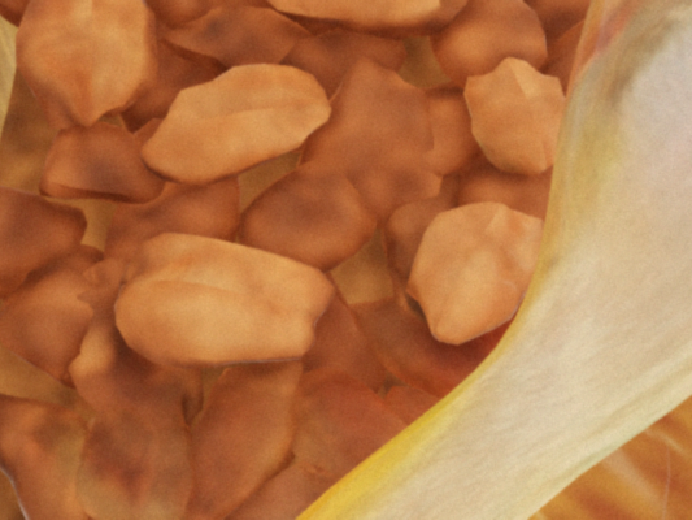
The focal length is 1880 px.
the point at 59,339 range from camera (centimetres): 32.6
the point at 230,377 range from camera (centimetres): 33.2
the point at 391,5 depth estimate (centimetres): 34.6
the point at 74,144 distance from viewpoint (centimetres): 34.1
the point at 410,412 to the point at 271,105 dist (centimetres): 6.0
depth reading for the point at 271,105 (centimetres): 33.7
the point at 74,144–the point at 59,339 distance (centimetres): 3.8
